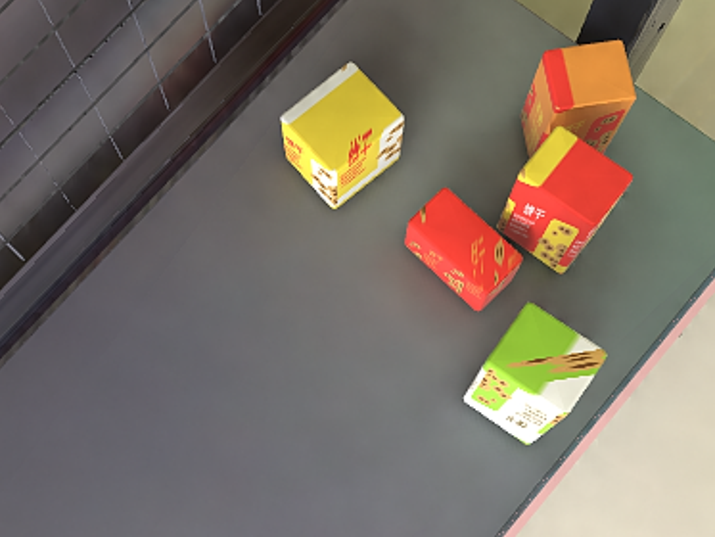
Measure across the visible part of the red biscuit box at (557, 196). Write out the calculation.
True size ≈ 5.7 cm
Edges: (520, 170), (599, 226)
Size in the image = √((599 − 520)² + (226 − 170)²) = 97 px
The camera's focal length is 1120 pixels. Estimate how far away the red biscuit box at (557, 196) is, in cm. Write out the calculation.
Depth = focal length × true size / size in the image = 1120 × 5.7 / 97 = 65.8 cm
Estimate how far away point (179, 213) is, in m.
0.790
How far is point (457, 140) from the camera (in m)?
0.789
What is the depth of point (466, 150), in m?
0.786
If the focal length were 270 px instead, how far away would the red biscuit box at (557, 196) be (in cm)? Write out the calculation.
Depth = focal length × true size / size in the image = 270 × 5.7 / 97 = 15.9 cm
